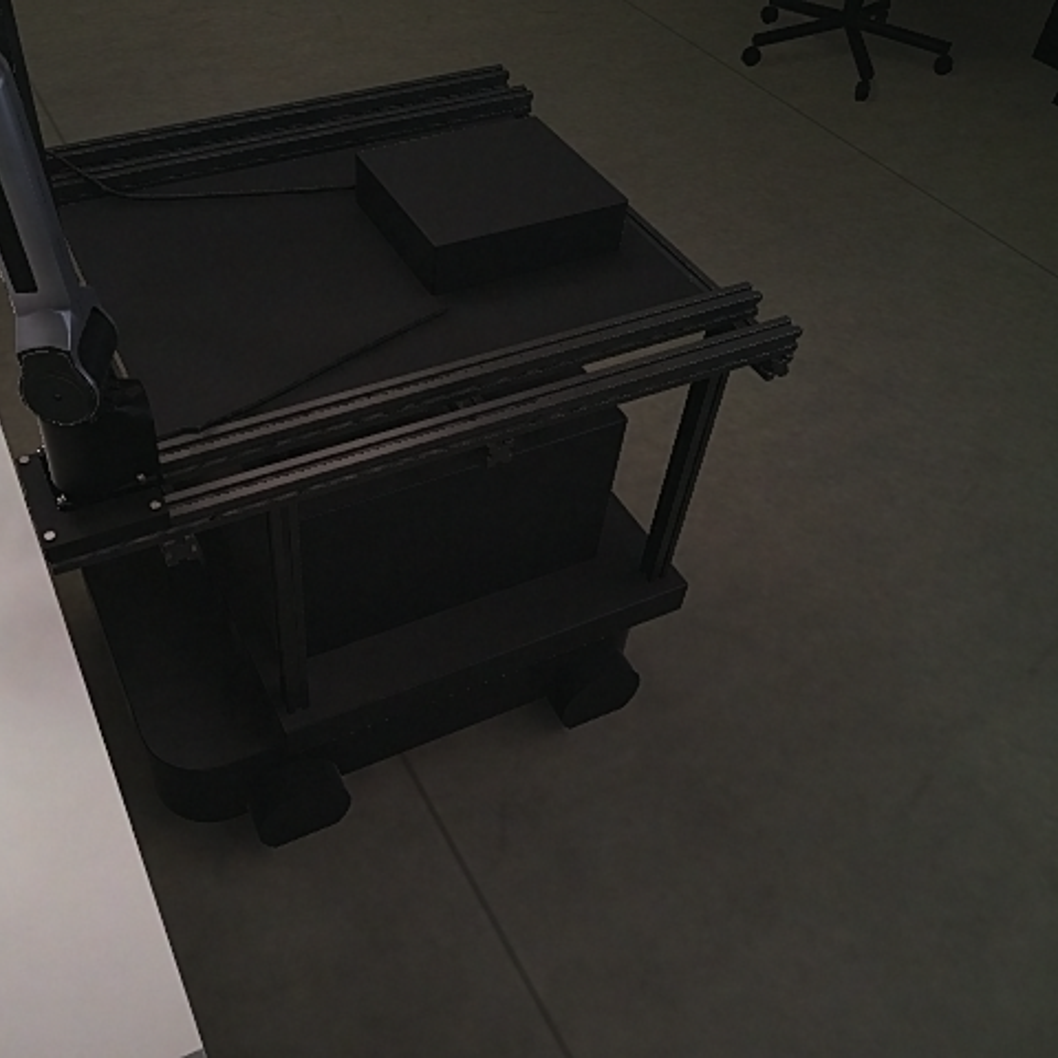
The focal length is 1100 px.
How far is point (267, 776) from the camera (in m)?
1.535
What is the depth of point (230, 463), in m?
1.092
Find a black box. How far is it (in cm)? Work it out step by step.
Location: (521, 219)
Endpoints: (377, 227), (605, 179)
Apparent span = √((605 - 377)² + (227 - 179)²) = 233 px
True span ≈ 28.4 cm
Distance = focal length × true span / apparent span = 1100 × 28.4 / 233 = 134.1 cm
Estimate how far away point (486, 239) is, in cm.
126.3
